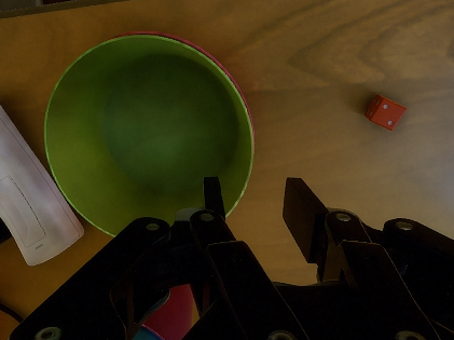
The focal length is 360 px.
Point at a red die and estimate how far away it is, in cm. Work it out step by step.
Location: (391, 113)
Opposite edges: (379, 124), (391, 100)
Size in the image = √((391 − 379)² + (124 − 100)²) = 27 px
Physical size ≈ 1.5 cm
Depth = focal length × physical size / size in the image = 360 × 1.5 / 27 = 20.0 cm
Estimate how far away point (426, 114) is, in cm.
21.8
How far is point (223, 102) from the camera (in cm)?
22.7
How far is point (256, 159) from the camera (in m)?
0.248
